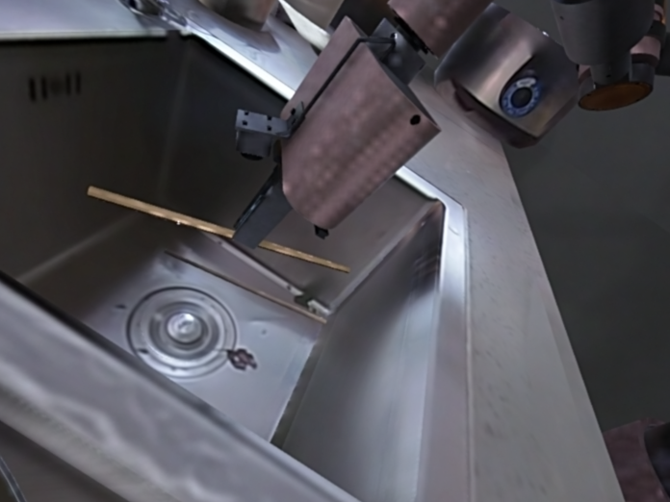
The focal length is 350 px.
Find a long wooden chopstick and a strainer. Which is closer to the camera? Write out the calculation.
Long wooden chopstick: pixel (153, 212), depth ≈ 28.0 cm
Strainer: pixel (175, 329), depth ≈ 35.9 cm
Comparison: 28.0 < 35.9
Closer to the camera: long wooden chopstick
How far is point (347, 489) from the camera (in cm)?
17.9
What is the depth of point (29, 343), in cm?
10.8
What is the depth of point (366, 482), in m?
0.168
